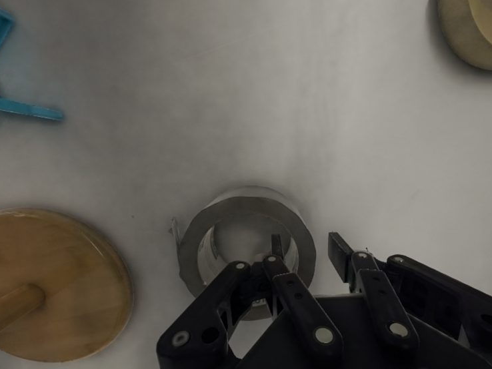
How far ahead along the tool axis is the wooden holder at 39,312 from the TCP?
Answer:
1.9 cm.
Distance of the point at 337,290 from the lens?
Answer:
21.9 cm.
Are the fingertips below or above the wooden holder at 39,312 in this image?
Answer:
Above.
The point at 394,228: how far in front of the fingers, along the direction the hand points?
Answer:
3.2 cm.
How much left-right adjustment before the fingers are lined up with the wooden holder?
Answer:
Left by 24.5 cm.
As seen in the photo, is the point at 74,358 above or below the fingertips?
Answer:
Below.
